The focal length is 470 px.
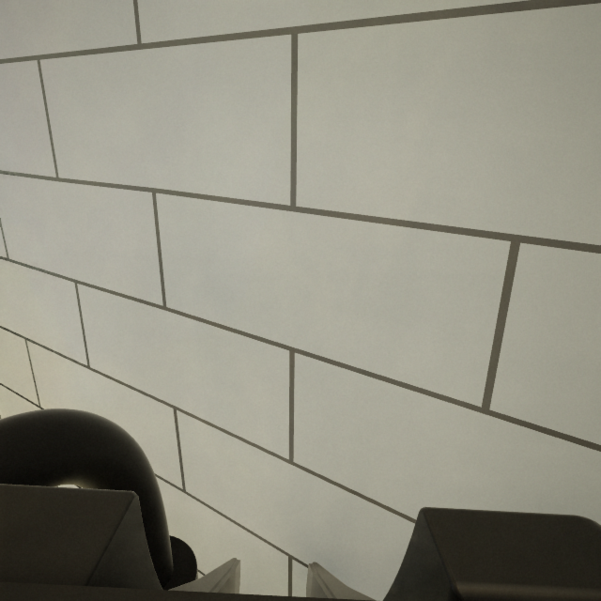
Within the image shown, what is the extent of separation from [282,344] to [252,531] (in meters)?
0.07

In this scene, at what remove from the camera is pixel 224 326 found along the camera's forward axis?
0.448ft

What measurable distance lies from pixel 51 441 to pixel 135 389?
81mm

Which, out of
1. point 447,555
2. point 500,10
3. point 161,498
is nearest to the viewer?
point 447,555

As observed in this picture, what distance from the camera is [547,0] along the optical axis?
73mm

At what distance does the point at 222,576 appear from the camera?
11.3 centimetres

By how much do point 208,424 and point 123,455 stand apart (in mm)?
40

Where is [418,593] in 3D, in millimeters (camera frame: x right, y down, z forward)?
(12, 30, 48)

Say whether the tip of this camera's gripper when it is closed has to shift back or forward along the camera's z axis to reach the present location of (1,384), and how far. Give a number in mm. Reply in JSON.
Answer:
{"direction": "forward", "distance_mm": 103}

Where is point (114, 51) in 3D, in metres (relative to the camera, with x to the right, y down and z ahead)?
(-0.051, -0.069, 0.129)

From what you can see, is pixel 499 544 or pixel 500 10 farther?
pixel 500 10

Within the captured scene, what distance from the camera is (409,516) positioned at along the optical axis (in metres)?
0.12

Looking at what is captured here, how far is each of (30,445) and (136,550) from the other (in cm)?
5.2

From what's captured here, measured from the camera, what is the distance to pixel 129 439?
0.401ft

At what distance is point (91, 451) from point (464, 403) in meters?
0.08

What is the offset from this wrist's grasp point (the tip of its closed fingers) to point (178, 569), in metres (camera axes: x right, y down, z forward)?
(-0.032, 0.004, 0.010)

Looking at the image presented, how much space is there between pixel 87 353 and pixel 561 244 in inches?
6.68

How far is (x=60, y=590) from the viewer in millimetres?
36

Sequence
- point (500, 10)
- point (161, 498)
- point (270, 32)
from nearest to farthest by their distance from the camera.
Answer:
1. point (500, 10)
2. point (270, 32)
3. point (161, 498)

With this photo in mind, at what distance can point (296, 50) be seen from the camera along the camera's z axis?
99mm

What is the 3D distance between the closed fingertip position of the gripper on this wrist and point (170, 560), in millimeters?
34

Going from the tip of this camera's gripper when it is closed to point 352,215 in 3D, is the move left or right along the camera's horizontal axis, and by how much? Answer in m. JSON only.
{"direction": "right", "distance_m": 0.019}

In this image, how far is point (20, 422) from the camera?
0.09 metres

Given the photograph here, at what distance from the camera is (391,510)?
0.398 feet

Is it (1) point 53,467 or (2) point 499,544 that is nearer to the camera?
(2) point 499,544

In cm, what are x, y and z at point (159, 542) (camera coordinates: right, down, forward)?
(-4.3, 7.3, 14.2)

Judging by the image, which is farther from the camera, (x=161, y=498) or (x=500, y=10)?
(x=161, y=498)
